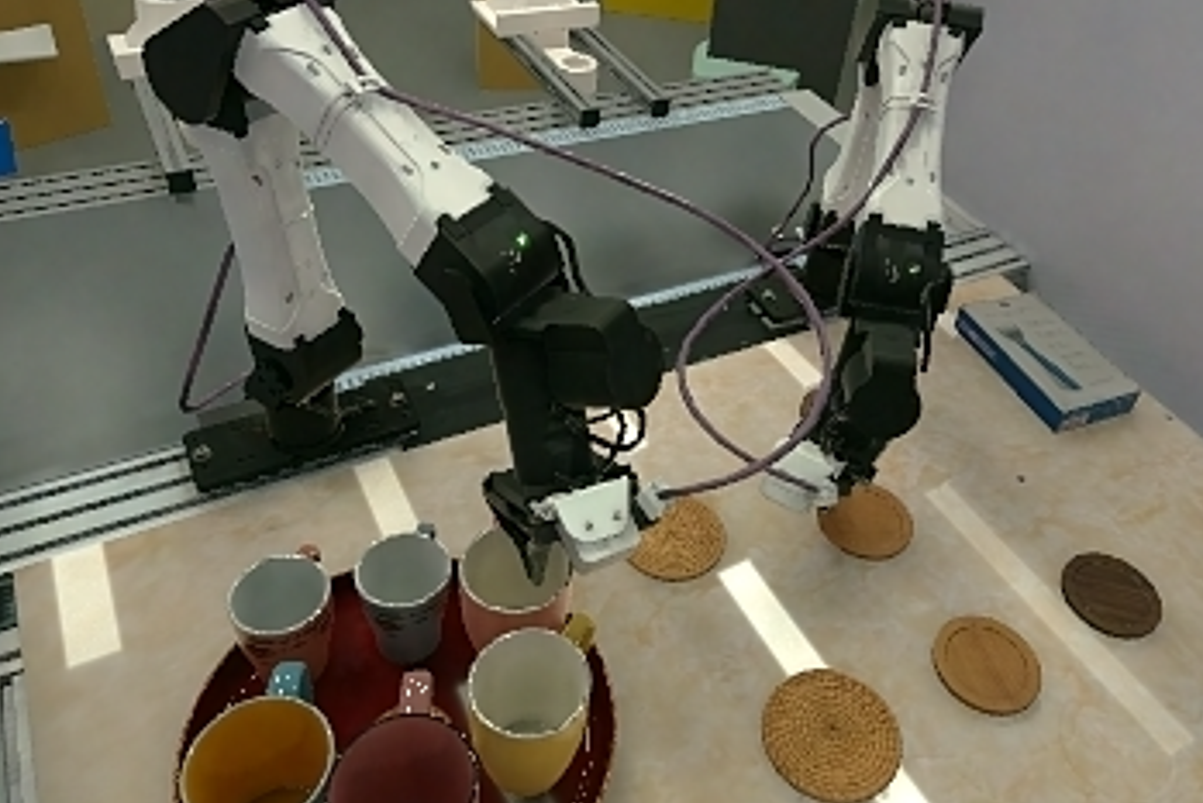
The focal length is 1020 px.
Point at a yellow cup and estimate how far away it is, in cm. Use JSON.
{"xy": [546, 694], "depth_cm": 75.1}
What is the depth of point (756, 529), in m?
0.949
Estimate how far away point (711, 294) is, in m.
1.226
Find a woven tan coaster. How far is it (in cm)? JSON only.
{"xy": [835, 756], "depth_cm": 77.5}
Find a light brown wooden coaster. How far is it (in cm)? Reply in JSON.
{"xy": [963, 656], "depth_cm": 86.0}
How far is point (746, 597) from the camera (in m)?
0.887
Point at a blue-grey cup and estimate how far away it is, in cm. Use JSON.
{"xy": [408, 594], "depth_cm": 81.6}
